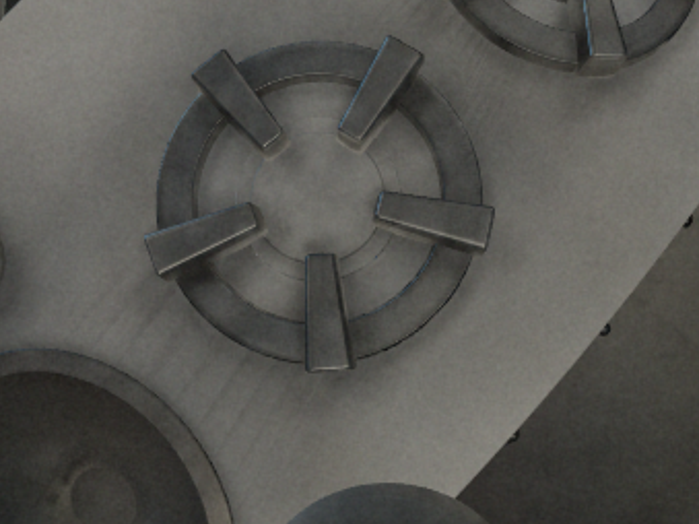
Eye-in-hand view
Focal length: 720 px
Report the depth value at point (555, 496). Tell me briefly.
It's about 28.2 in away.
Camera distance of point (147, 289)? Tell me briefly.
Roughly 11.6 in.
How far back from the lens is point (250, 240)? Tell me briefly.
Depth: 11.3 in.
